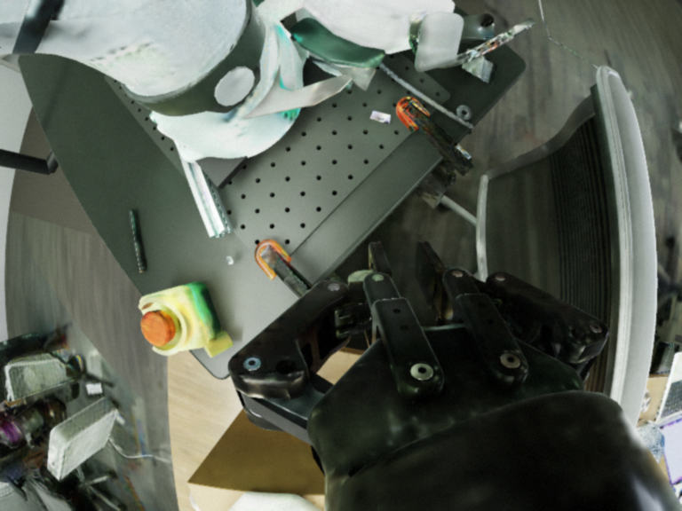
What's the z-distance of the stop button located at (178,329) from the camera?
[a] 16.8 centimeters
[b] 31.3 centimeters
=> b
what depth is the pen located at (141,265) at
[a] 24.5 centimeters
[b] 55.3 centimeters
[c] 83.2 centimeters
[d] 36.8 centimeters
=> d
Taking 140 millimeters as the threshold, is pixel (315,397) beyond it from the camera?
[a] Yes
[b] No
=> b
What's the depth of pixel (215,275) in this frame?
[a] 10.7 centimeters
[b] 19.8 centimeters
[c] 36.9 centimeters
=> c
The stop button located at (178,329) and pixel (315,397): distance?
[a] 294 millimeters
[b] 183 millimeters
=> a
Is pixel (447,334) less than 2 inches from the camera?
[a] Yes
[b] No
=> b
